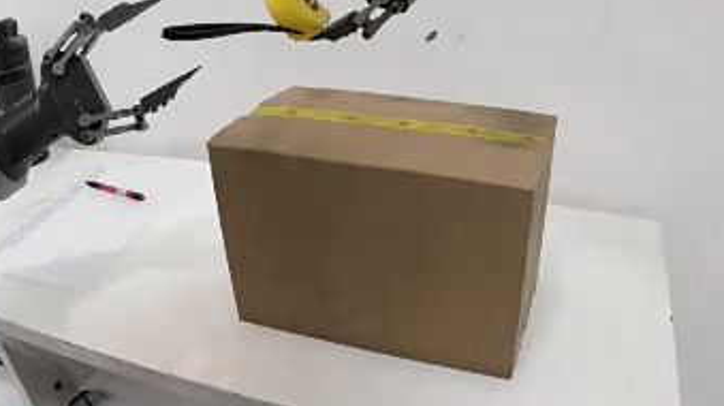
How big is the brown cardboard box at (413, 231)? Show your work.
Real size ≈ 26.9 cm
Opposite edges: (218, 207), (542, 248)
Apparent size = √((542 − 218)² + (248 − 207)²) = 327 px
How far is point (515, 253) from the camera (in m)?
0.433
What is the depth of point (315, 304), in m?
0.512
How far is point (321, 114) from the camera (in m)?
0.498
